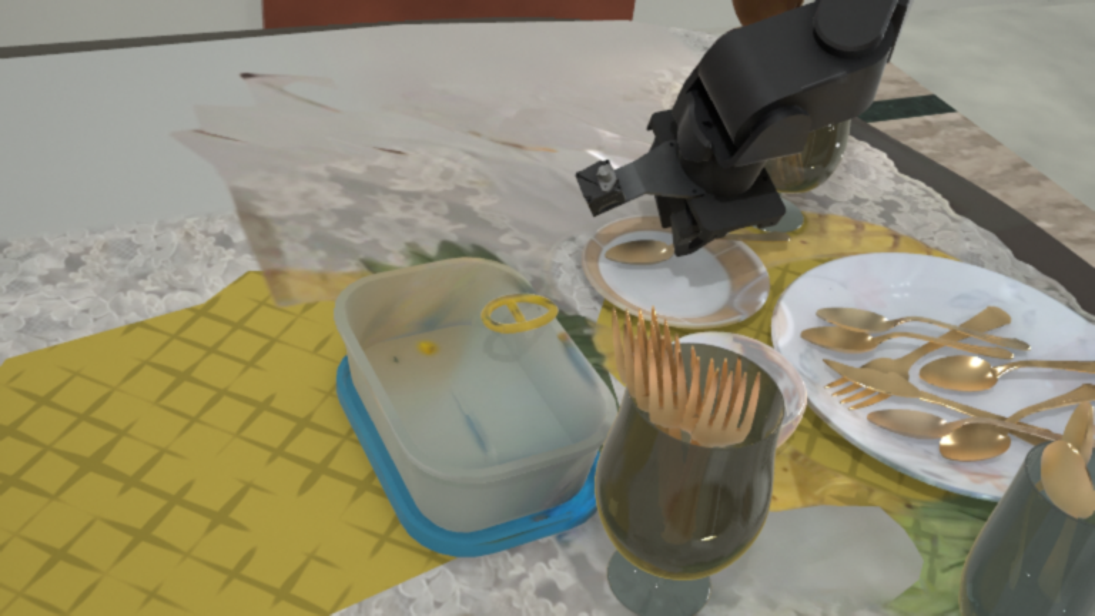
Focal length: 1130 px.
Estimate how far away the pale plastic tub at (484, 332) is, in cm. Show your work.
Real size ≈ 13.0 cm
Edges: (379, 433), (568, 335)
Size in pixels = sqrt((568 - 379)^2 + (433 - 335)^2) = 213 px
Depth = focal length * real size / size in pixels = 1130 * 13.0 / 213 = 69.0 cm
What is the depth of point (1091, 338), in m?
0.833
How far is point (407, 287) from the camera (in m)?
0.735
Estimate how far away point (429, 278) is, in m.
0.740
